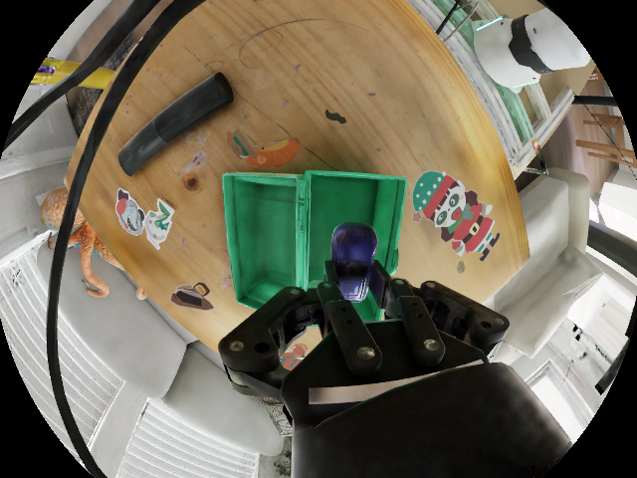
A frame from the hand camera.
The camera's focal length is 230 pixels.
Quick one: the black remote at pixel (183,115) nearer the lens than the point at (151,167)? Yep
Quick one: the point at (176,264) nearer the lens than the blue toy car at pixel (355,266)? Nope
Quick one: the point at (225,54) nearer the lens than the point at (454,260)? Yep
